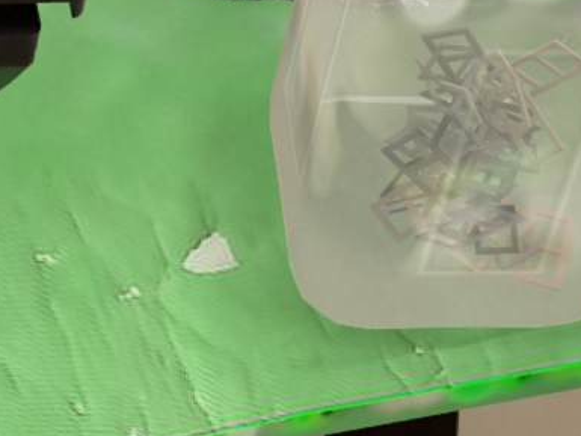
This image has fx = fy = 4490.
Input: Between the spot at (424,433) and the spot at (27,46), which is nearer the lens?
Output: the spot at (27,46)
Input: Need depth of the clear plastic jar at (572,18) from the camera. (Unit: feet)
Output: 4.3 ft
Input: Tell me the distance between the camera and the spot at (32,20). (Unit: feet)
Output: 4.2 ft
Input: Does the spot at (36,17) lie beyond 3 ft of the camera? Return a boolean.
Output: true
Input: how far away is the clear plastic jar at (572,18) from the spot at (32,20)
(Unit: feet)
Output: 0.5 ft
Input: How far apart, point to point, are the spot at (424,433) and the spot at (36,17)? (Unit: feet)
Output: 1.3 ft
